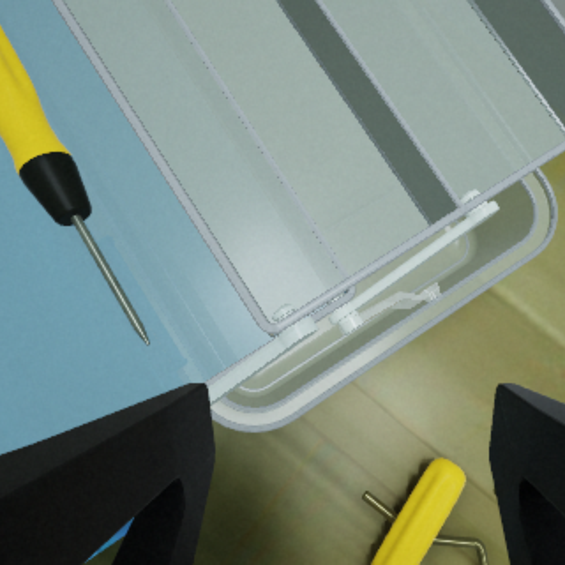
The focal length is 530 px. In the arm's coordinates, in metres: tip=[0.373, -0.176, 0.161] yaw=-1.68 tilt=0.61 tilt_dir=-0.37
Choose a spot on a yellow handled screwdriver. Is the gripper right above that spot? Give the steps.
Yellow handled screwdriver: pixel (442, 481)
Where the gripper would land: (301, 408)
Error right in the image ≈ 0.064 m
Error up in the image ≈ -0.031 m
Image right, in the arm's axes = (cos(yaw), sin(yaw)) = (cos(-1.68), sin(-1.68)) = (-0.109, -0.994)
Image up, in the arm's axes = (-sin(yaw), cos(yaw)) = (0.994, -0.109)
Move = error right × image right + error up × image up = 0.064 × (-0.109, -0.994) + (-0.031) × (0.994, -0.109) = (-0.038, -0.060) m
New position = tip + move = (0.373, -0.176) + (-0.038, -0.060) = (0.335, -0.236) m
Distance to move = √((-0.038)² + (-0.060)²) = 0.071 m
Lined up (within 0.02 m)? 0.071 ≥ 0.02, so no
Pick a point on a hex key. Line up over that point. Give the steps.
Hex key: pixel (481, 546)
Where the gripper would land: (301, 408)
Error right in the image ≈ 0.087 m
Error up in the image ≈ -0.062 m
Image right, in the arm's axes = (cos(yaw), sin(yaw)) = (cos(-1.68), sin(-1.68)) = (-0.109, -0.994)
Image up, in the arm's axes = (-sin(yaw), cos(yaw)) = (0.994, -0.109)
Move = error right × image right + error up × image up = 0.087 × (-0.109, -0.994) + (-0.062) × (0.994, -0.109) = (-0.071, -0.080) m
New position = tip + move = (0.373, -0.176) + (-0.071, -0.080) = (0.302, -0.256) m
Distance to move = √((-0.071)² + (-0.080)²) = 0.107 m
Lined up already (within 0.02 m)? 0.107 ≥ 0.02, so no
